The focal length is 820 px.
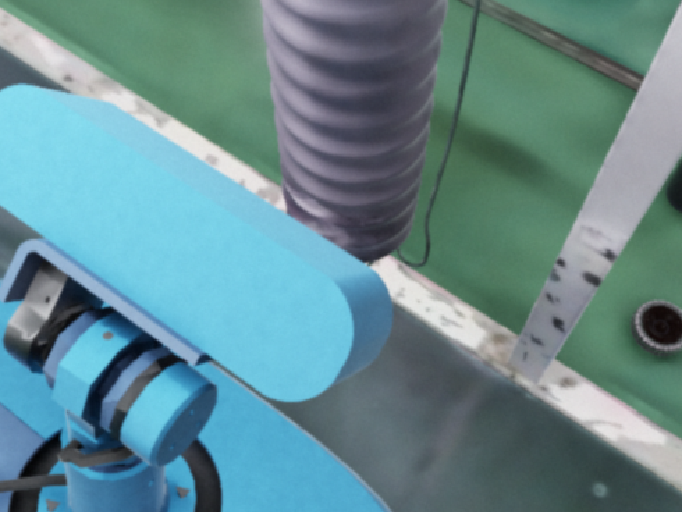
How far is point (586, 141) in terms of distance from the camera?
1.011 m

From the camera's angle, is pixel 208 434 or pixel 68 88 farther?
pixel 68 88

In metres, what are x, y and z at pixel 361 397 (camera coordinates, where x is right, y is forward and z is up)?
(0.021, 0.842, -0.144)

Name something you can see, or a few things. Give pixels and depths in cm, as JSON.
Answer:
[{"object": "white rail", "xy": [649, 454], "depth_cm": 81.0}, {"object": "grey ribbed duct hose", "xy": [359, 31], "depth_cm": 37.1}]

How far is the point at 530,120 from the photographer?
102.7 centimetres

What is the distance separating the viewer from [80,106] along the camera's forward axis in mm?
282

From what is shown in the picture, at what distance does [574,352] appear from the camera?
0.885 m

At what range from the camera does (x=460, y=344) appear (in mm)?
864

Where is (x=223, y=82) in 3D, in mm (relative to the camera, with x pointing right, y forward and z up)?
(-152, 1058, 225)

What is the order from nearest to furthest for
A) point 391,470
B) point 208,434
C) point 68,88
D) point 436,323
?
point 208,434
point 391,470
point 436,323
point 68,88

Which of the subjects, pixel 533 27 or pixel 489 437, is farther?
pixel 533 27

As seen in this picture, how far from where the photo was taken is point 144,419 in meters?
0.271

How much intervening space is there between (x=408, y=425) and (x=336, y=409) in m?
0.074

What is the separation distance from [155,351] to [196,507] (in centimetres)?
12.9

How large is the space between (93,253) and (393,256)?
68.4 centimetres

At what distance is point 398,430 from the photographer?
32.52 inches

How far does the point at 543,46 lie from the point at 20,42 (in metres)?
0.686

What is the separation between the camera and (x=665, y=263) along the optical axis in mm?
933
